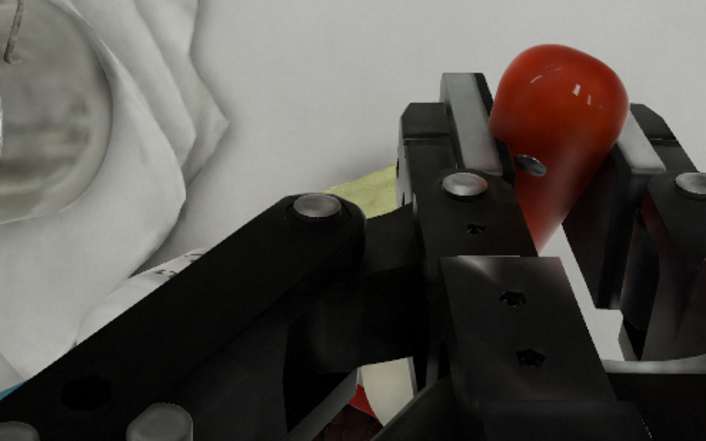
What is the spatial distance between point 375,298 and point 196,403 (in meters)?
0.030

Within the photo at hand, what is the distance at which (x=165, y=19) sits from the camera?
0.403 meters

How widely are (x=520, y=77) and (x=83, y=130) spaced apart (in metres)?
0.286

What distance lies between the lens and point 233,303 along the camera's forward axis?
10.7cm

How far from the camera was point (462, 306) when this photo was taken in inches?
3.89

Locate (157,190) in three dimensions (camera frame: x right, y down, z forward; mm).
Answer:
(-75, -12, 401)

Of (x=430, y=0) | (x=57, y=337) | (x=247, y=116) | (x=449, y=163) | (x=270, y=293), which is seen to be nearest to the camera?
(x=270, y=293)

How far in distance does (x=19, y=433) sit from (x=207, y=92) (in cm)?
32.1

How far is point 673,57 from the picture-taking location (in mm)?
334

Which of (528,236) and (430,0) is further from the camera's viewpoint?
(430,0)

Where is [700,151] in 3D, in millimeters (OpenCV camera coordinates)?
(110, -22, 335)

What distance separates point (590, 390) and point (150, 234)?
337 millimetres

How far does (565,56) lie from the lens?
0.131 m

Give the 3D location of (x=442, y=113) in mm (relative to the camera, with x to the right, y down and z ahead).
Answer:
(13, -16, 159)

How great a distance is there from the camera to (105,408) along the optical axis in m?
0.092

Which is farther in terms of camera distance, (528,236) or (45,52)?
(45,52)

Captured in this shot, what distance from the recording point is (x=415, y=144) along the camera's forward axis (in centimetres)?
15.1

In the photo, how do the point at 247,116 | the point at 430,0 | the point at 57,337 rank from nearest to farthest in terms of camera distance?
the point at 430,0, the point at 247,116, the point at 57,337

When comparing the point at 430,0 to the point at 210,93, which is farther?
the point at 210,93

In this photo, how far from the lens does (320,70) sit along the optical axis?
15.12 inches

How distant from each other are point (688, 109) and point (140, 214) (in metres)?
0.207

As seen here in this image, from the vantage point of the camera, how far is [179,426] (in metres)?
0.091

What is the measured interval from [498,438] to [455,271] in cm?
2.7
